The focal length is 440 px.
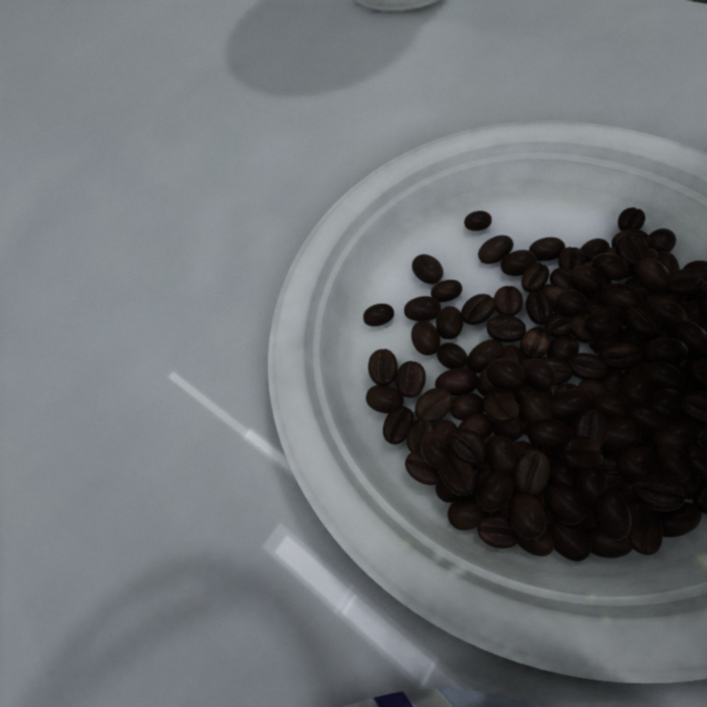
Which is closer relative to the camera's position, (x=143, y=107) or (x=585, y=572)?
(x=585, y=572)

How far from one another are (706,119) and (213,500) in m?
0.203

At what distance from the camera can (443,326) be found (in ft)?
0.417

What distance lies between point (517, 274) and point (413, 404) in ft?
0.167

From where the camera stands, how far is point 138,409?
5.49 inches

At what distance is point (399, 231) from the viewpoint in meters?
0.147

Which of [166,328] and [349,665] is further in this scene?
[166,328]

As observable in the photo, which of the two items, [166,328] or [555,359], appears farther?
[166,328]

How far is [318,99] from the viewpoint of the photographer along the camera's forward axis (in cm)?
18.9

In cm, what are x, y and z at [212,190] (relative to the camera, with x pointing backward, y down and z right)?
(-17.6, -6.5, -5.6)

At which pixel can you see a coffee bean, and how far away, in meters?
(418,312), 0.130 meters

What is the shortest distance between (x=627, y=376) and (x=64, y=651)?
0.528 ft

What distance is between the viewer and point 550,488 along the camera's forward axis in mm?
101

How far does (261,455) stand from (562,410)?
81 mm

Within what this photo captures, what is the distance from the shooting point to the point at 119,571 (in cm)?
11.9

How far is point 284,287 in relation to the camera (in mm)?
132

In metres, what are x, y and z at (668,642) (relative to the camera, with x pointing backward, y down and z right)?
(-0.082, 0.054, 0.059)

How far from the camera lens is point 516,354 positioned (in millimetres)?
119
